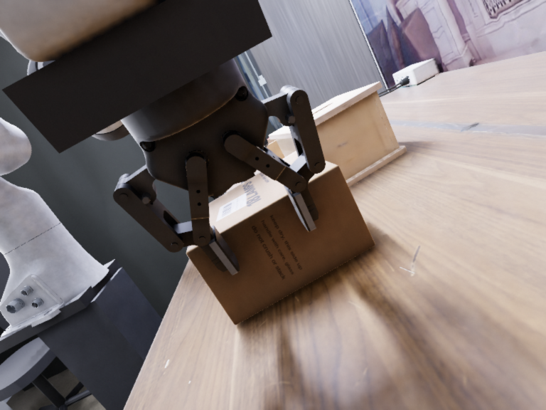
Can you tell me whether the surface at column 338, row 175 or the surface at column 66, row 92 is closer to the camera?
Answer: The surface at column 66, row 92
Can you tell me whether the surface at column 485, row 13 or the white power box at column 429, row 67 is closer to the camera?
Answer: The surface at column 485, row 13
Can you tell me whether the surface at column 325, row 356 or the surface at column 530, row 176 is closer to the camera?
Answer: The surface at column 325, row 356
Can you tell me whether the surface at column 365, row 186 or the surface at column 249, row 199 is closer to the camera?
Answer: The surface at column 249, row 199
